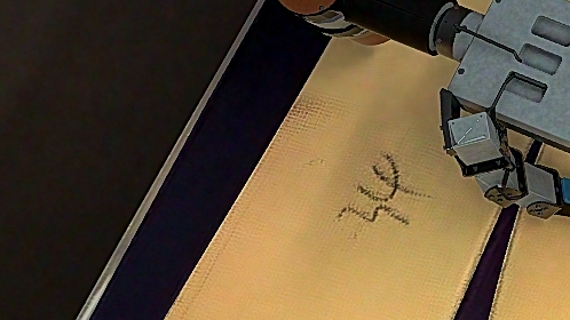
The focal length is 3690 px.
### Depth of the spot at (x=236, y=198) from the viewer? Round it.
around 3.0 m

### In this image, is the spot at (x=565, y=105) over 3.6 m away from the camera?
no

### How long would a straight line from the spot at (x=234, y=270) to the spot at (x=480, y=1) be? Round it.
around 0.3 m

### What's the distance from my viewpoint to the spot at (x=480, y=1)? Round it.
around 3.0 m

### dist the spot at (x=252, y=282) to the spot at (x=565, y=105)? Round it.
around 0.3 m

### Quick check: how far is the spot at (x=349, y=176) from the spot at (x=117, y=301)? Round it.
around 0.2 m

### Camera distance of the spot at (x=234, y=270)? Round it.
around 2.9 m

